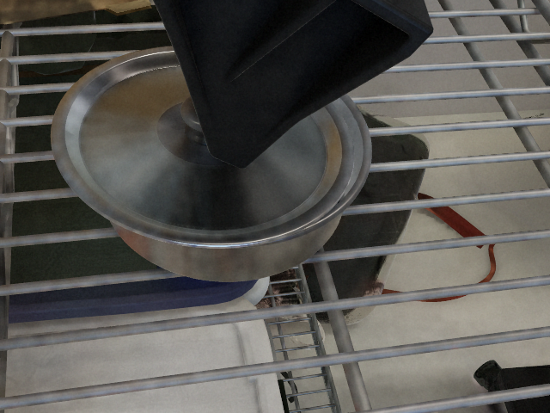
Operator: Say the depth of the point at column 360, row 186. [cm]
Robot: 24.0
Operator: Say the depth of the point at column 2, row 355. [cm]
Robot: 25.0
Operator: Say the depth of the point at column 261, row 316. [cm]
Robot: 24.0
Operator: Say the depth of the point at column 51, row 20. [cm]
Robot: 80.8
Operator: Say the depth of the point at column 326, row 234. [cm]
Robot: 24.8
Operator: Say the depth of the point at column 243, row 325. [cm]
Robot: 72.4
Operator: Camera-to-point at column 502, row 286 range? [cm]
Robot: 25.7
